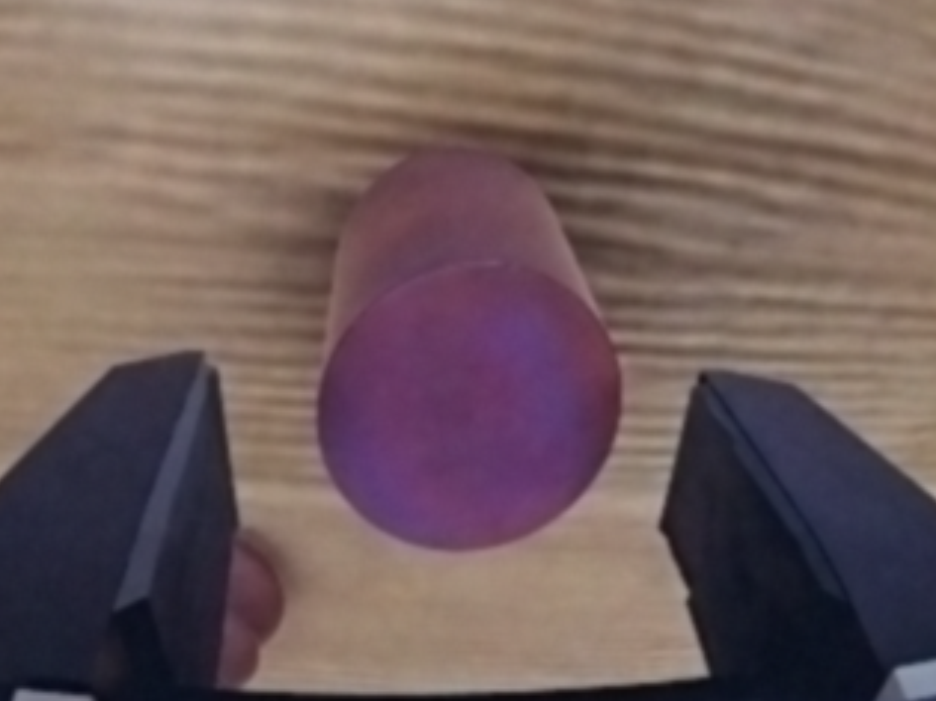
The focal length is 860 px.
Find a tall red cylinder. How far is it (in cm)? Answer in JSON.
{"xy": [512, 423], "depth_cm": 9.8}
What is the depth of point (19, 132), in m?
0.122
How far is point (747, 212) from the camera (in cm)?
12.8
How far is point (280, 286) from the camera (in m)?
0.134
